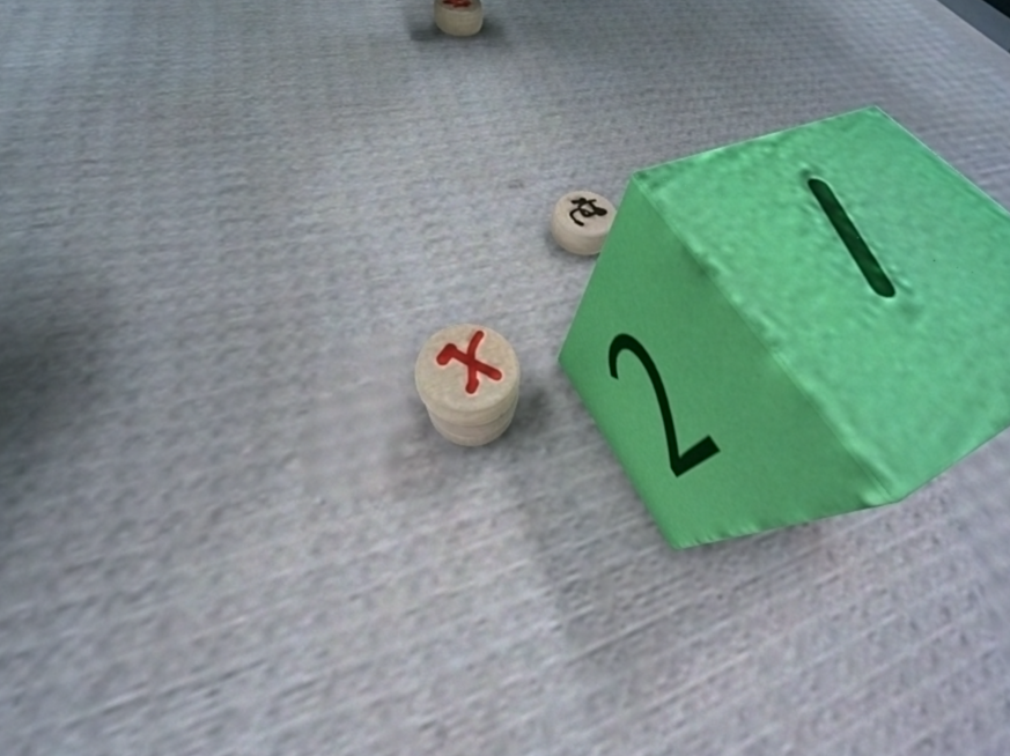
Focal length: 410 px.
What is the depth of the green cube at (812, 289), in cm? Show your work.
True size ≈ 6.6 cm
Endpoints: (725, 146), (928, 481)
Size in the image = √((928 − 725)² + (481 − 146)²) = 392 px
Distance = focal length × true size ÷ size in the image = 410 × 6.6 ÷ 392 = 6.9 cm
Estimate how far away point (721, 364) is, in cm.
7.1
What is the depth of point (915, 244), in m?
0.074
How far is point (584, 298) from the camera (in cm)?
10.4
